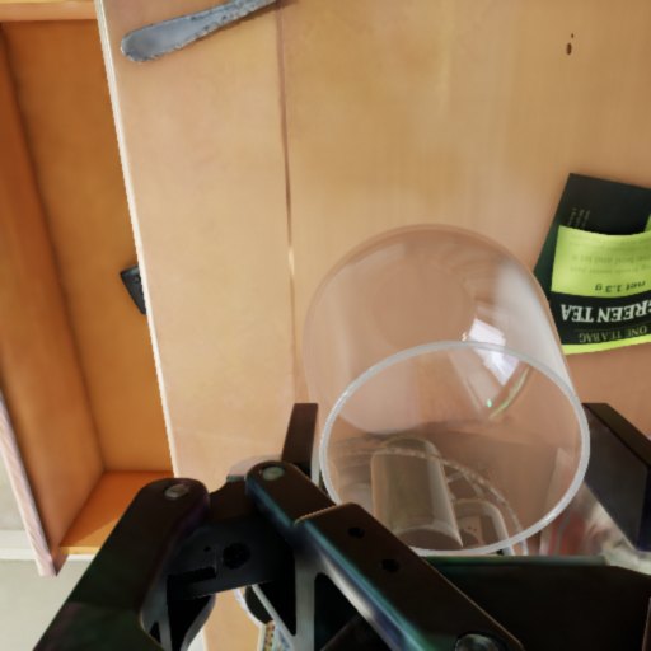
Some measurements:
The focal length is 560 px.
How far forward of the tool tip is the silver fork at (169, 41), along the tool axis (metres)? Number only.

0.124

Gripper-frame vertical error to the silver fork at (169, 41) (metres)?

0.135 up

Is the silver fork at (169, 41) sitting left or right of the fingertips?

left

